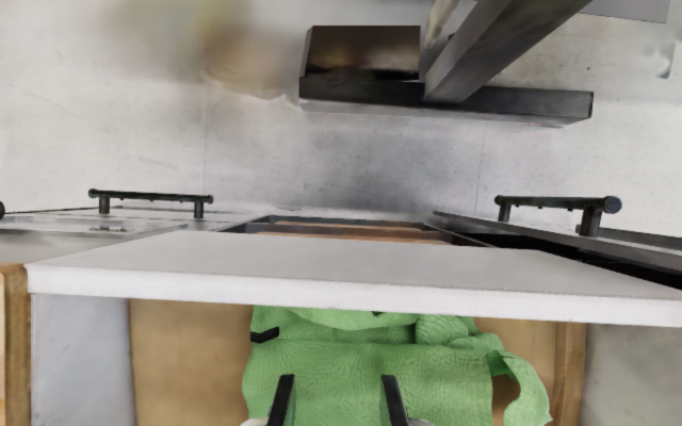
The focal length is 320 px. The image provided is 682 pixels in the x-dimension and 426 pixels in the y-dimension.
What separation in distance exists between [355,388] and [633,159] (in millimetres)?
860

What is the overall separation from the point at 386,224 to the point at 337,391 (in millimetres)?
493

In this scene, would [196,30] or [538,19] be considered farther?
[196,30]

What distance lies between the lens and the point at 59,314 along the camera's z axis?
0.549 ft

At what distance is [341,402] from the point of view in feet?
0.63

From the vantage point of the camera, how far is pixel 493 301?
15.3 centimetres

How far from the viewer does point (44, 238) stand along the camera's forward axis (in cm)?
28.0

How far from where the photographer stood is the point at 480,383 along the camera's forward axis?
163mm

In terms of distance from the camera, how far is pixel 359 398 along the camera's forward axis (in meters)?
0.19

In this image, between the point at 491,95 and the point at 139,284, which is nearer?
the point at 139,284

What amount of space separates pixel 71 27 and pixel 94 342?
0.81 m

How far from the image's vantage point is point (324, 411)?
198 millimetres

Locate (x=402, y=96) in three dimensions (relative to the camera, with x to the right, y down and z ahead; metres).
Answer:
(0.119, -0.226, 0.614)

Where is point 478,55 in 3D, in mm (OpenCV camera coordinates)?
(182, -207, 417)

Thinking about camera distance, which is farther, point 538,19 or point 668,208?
point 668,208

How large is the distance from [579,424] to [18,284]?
0.35 m

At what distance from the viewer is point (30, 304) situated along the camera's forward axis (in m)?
0.15
